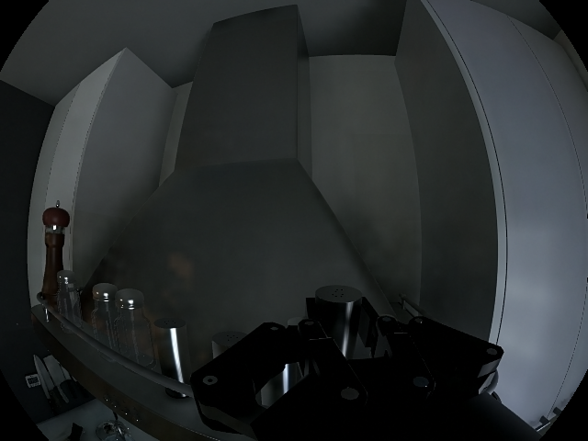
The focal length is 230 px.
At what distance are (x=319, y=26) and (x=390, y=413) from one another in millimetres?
826

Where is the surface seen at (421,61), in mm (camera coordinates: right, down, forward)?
(310, -389, 396)

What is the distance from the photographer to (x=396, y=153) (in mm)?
585

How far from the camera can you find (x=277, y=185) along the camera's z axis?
35.2cm

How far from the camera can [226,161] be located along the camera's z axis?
1.337 feet

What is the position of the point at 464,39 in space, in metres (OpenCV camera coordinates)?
(0.338, -0.358, 0.254)

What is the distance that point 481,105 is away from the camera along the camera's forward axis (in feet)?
0.80

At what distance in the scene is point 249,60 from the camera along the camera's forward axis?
0.43 meters

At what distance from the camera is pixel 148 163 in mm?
666

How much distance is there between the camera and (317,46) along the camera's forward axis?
620mm

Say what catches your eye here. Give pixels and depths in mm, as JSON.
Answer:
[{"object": "cabinet door", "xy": [530, 165], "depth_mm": 217}]

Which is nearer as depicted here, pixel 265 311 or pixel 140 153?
pixel 265 311

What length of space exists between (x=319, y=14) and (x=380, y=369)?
78.9cm

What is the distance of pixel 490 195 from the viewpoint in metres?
0.24

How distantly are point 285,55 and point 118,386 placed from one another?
632 millimetres

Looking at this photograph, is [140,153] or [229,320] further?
[140,153]

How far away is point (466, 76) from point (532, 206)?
238 millimetres

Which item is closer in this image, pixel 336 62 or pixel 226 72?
pixel 226 72
